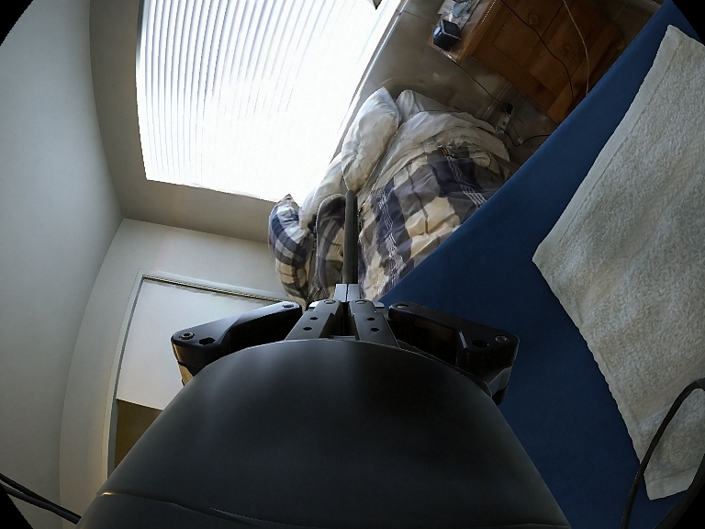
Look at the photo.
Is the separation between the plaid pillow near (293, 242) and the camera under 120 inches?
yes
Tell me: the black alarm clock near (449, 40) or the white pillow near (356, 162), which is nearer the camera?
the black alarm clock
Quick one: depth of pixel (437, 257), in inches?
13.8 inches
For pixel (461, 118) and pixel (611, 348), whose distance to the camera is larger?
pixel (461, 118)
